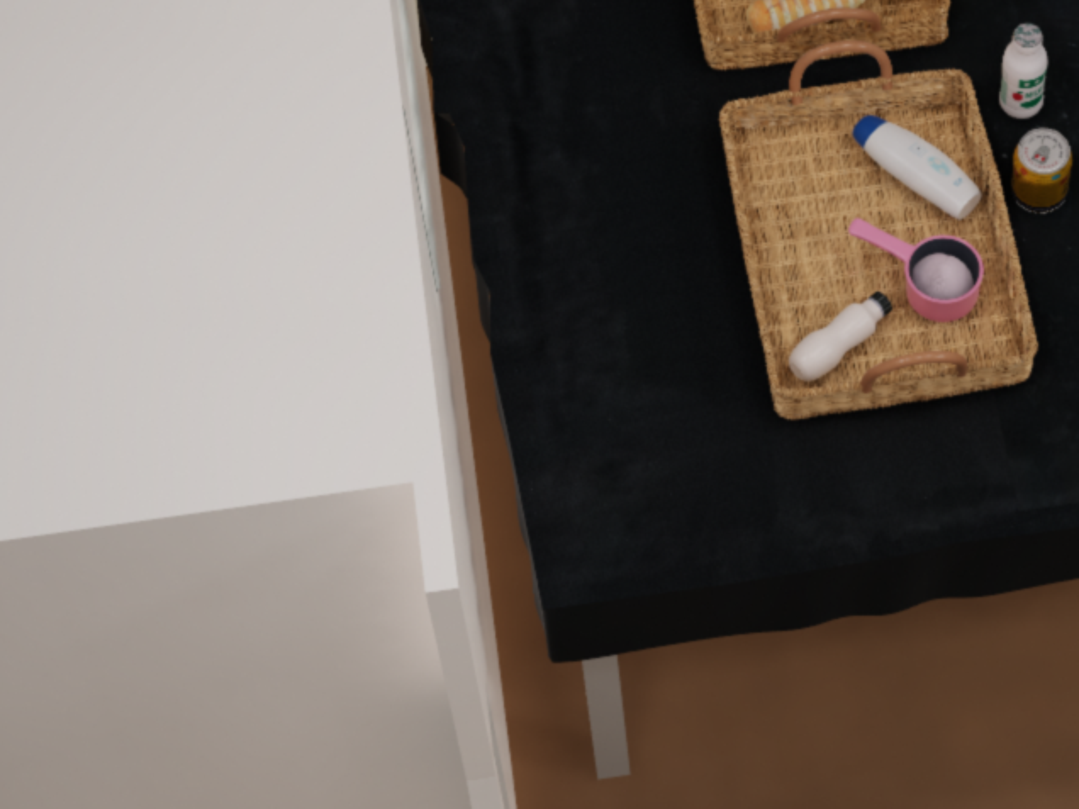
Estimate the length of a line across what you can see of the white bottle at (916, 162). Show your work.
Physical size ≈ 16.2 cm
Opposite edges: (859, 120), (974, 206)
Size in the image = √((974 - 859)² + (206 - 120)²) = 144 px
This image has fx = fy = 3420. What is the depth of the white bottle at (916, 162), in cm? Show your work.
Distance from the camera = focal length × physical size / size in the image = 3420 × 16.2 / 144 = 384.8 cm
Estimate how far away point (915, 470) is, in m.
3.618
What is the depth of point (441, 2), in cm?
393.3
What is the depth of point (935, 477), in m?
3.614
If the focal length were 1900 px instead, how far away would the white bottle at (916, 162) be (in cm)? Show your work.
Distance from the camera = focal length × physical size / size in the image = 1900 × 16.2 / 144 = 213.8 cm
